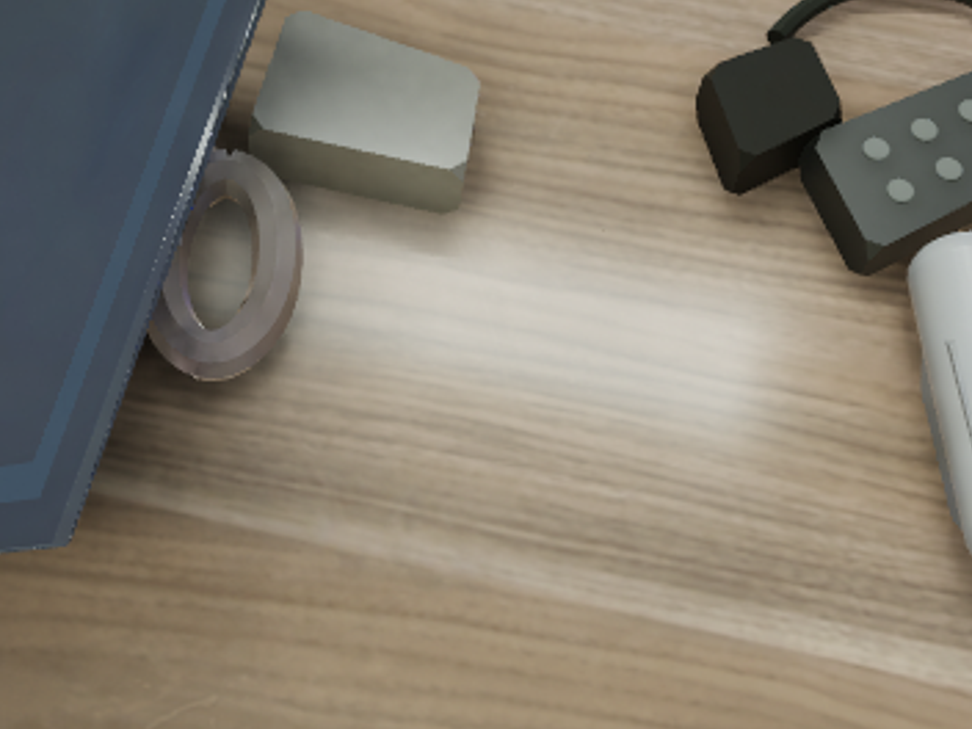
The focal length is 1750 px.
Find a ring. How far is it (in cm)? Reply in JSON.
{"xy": [219, 349], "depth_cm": 52.8}
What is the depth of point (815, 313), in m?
0.558
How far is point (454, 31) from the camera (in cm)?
60.5
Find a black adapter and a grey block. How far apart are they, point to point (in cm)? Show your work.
Black adapter: pixel (752, 128), depth ≈ 56.1 cm
Grey block: pixel (349, 84), depth ≈ 56.2 cm
Offset in the image plane ≈ 13.0 cm
Depth offset = 56.2 − 56.1 = 0.1 cm
Straight-line distance = √(offset in the image plane² + depth offset²) = √(13.0² + 0.1²) = 13.0 cm
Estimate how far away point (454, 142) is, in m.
0.552
